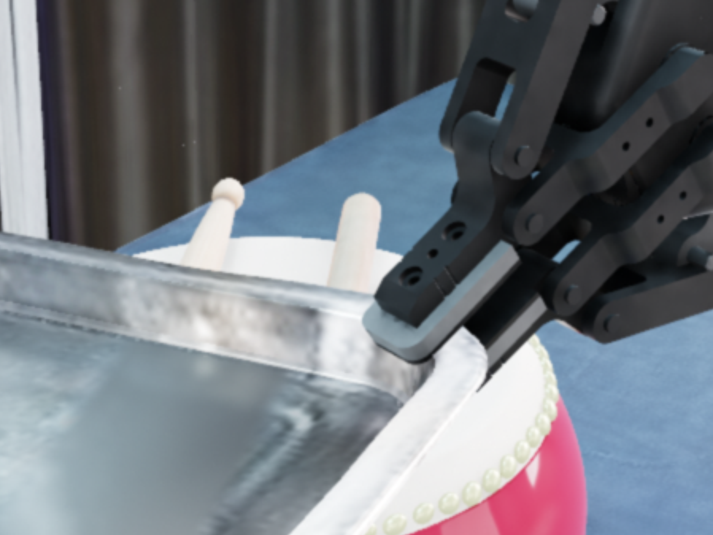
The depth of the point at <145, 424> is 448 millimeters.
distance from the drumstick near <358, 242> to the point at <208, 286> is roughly 228 millimeters
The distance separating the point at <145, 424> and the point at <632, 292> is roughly 133 millimeters.
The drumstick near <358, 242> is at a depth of 709 millimeters.
